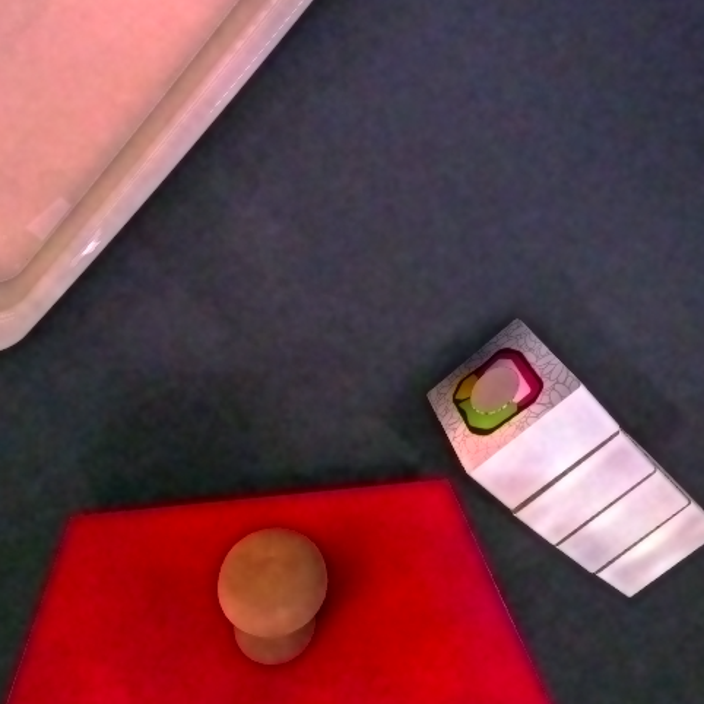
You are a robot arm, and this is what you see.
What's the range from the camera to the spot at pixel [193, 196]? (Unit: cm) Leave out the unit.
13.5

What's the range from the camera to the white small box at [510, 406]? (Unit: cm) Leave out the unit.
15.1

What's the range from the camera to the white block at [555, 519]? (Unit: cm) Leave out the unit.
16.3

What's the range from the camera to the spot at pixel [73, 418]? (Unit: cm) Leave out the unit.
16.2

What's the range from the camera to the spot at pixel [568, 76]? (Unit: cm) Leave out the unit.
13.7

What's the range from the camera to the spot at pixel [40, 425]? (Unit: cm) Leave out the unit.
16.1

